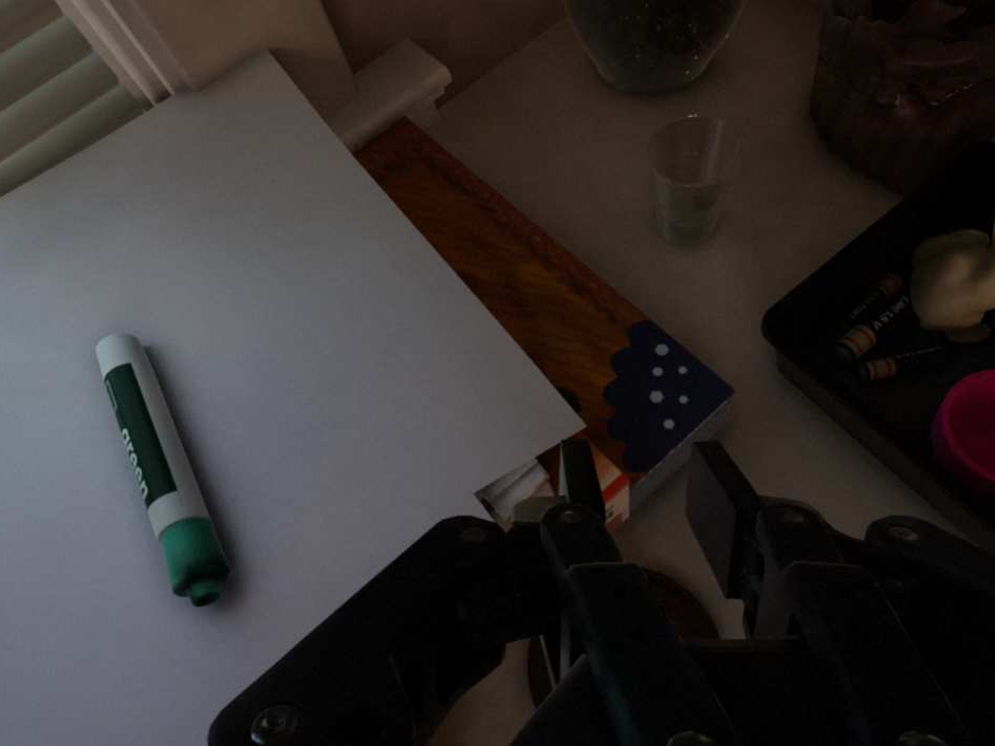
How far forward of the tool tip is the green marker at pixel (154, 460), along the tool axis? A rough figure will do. approx. 3 in
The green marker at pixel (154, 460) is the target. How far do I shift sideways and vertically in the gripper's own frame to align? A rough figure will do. left: 6 in; down: 1 in
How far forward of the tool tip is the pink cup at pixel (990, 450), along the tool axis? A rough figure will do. approx. 6 in
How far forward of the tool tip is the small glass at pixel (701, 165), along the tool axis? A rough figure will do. approx. 10 in
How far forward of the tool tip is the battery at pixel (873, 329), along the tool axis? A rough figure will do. approx. 7 in
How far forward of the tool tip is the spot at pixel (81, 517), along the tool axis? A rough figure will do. approx. 3 in
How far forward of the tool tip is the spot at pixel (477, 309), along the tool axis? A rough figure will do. approx. 5 in
